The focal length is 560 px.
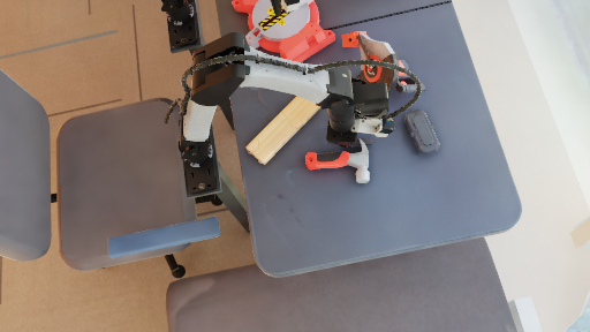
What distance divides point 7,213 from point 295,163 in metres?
0.737

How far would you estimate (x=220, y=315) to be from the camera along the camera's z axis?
1.499 metres

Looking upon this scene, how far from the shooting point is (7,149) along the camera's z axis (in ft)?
4.797

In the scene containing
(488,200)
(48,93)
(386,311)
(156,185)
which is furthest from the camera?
(48,93)

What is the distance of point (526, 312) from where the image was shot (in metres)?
1.443

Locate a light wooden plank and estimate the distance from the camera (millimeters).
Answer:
[267, 143], 1353 millimeters

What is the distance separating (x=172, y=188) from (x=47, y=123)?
44.5 centimetres

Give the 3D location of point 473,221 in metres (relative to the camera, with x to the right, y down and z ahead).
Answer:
(0.397, 0.125, 1.243)

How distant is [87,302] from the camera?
2.019 m

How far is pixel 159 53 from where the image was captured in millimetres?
2363

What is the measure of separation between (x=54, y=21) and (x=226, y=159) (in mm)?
1076

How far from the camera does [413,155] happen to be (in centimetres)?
131.5

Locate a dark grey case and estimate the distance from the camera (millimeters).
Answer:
(424,130), 1306 millimeters

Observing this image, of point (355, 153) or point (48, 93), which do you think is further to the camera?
point (48, 93)

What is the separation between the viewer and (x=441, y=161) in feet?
4.268

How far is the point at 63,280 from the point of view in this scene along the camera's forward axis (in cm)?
205.9

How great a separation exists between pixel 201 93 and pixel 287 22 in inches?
20.47

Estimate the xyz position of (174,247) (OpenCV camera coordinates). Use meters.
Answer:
(-0.346, 0.234, 1.604)

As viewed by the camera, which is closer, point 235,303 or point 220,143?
point 235,303
